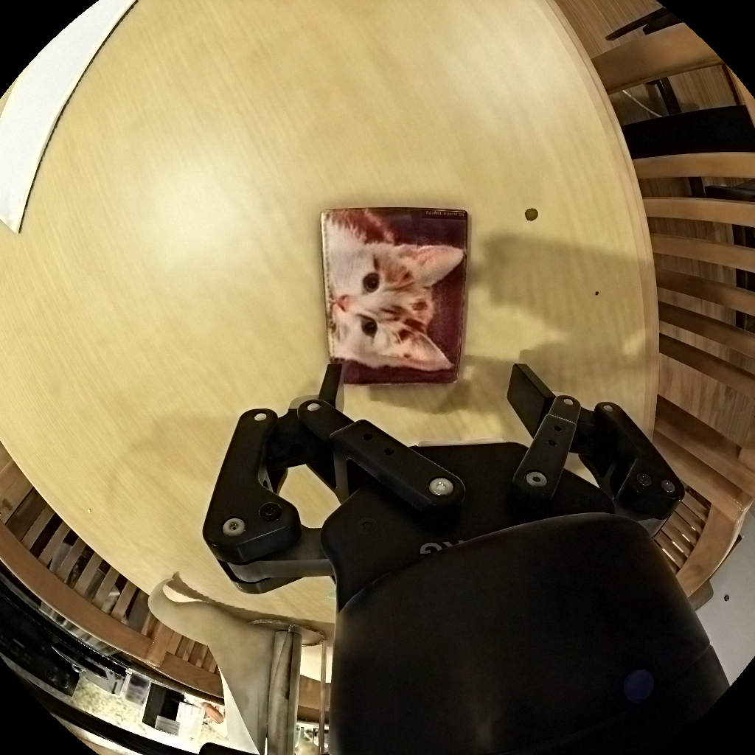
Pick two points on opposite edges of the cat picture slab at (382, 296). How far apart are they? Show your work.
Physical size ≈ 7.5 cm
Edges: (324, 296), (465, 296)
Apparent size = 465 - 324 = 141 px
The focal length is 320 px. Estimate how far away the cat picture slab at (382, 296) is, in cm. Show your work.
Depth = focal length * physical size / apparent size = 320 * 7.5 / 141 = 17.0 cm
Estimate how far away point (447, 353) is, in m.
0.180
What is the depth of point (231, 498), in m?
0.073
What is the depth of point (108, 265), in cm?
15.1
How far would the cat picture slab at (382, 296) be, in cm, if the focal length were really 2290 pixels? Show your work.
Depth = focal length * physical size / apparent size = 2290 * 7.5 / 141 = 121.8 cm
